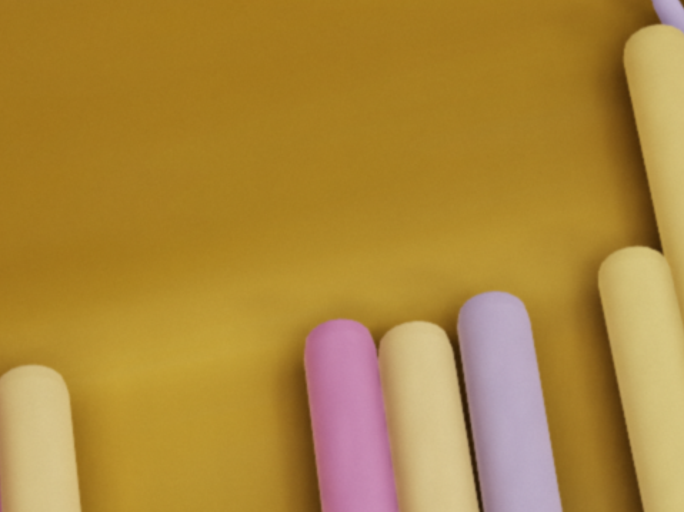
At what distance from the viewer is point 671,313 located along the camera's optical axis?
55.1cm

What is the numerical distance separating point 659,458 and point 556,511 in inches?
0.79

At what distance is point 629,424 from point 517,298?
0.104 feet

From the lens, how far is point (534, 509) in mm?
525

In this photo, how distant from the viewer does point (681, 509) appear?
524 millimetres

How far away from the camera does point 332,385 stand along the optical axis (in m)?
0.54

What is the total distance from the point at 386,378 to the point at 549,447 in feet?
0.10

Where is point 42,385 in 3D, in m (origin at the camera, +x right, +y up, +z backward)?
(-0.052, -0.022, -0.545)

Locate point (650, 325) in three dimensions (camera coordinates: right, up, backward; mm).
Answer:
(54, -12, -547)

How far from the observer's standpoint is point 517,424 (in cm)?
53.5

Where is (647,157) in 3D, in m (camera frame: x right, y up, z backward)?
(0.056, 0.018, -0.576)

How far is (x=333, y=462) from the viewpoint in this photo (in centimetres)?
53.3

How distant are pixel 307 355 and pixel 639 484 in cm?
6.3

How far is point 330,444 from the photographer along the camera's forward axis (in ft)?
1.76

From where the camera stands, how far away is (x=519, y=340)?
1.796ft

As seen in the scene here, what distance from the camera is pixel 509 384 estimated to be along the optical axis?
0.54 metres
